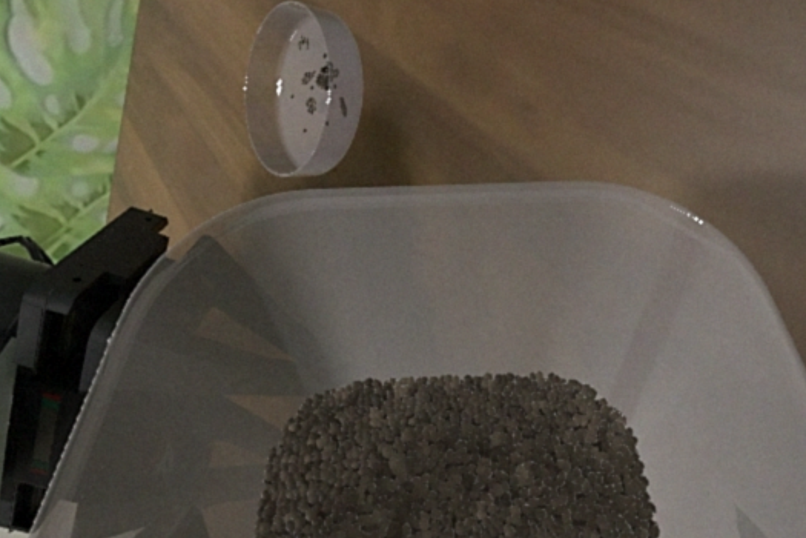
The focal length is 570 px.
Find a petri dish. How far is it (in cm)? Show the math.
Position in the image: (287, 125)
Edges: (303, 3), (303, 176)
Size in pixels = 176 − 3 = 173 px
Physical size ≈ 9.0 cm
Depth = focal length × physical size ÷ size in pixels = 570 × 9.0 ÷ 173 = 29.7 cm
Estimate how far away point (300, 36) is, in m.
0.312
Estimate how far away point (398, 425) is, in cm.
12.2
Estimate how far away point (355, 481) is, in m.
0.114
